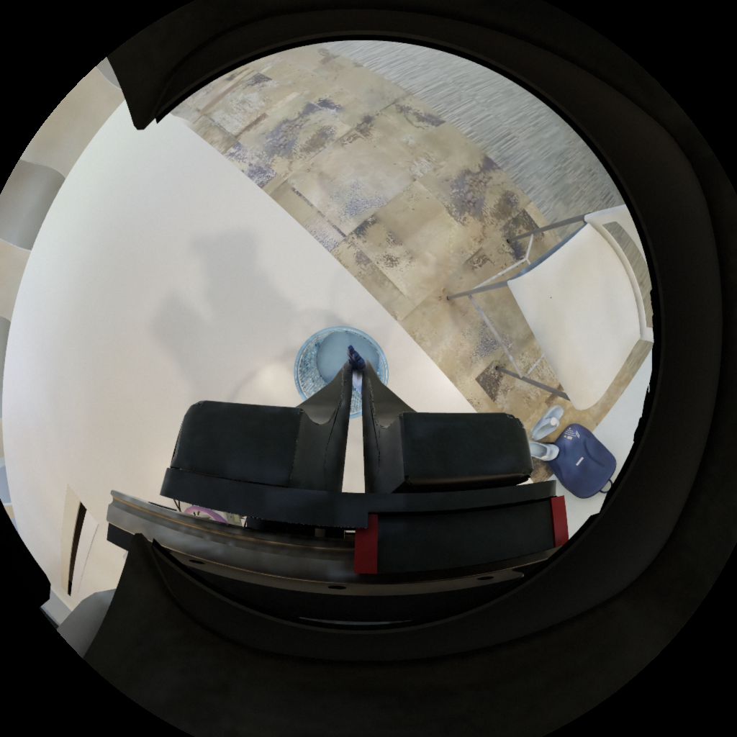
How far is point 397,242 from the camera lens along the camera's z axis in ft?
4.30

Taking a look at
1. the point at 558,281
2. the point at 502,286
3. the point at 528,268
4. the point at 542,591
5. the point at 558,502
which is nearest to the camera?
the point at 542,591

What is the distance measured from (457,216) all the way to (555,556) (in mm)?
1578

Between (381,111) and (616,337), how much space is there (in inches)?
65.56

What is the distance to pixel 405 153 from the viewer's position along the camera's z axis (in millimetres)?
1218

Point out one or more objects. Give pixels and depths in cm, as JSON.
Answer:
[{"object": "navy rucksack", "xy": [576, 468], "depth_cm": 128.8}, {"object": "white chair", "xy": [572, 323], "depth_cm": 66.4}, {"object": "sandal", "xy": [543, 424], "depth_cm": 142.9}]

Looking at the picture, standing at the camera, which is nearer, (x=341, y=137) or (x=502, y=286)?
(x=502, y=286)

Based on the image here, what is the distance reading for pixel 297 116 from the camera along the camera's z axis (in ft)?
3.81

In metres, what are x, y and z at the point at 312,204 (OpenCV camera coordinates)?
(-0.291, -0.853, 1.274)

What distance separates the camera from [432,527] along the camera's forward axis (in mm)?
31

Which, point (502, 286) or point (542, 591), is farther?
point (502, 286)

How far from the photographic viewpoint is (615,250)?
635 millimetres

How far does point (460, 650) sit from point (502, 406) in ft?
5.40

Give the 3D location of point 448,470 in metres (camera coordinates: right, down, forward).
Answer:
(0.010, 0.013, 0.033)

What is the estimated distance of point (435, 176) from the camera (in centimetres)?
124.3

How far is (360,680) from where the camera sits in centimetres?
1.0

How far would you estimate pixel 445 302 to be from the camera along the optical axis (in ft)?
4.48

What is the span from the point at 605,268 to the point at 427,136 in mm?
1215
